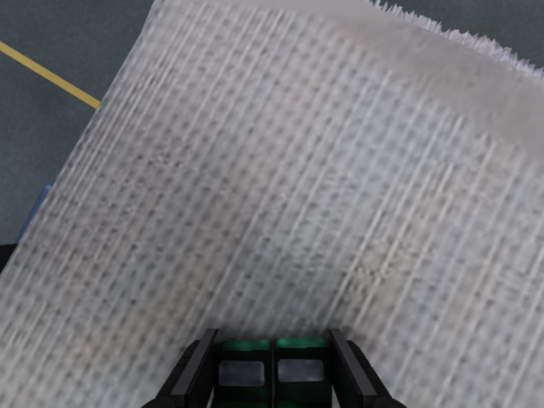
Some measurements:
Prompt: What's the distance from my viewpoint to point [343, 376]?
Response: Close to 0.072 m.

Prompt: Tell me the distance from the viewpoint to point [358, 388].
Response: The camera is 0.061 m from point [358, 388].

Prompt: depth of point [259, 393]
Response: 0.083 m from the camera.

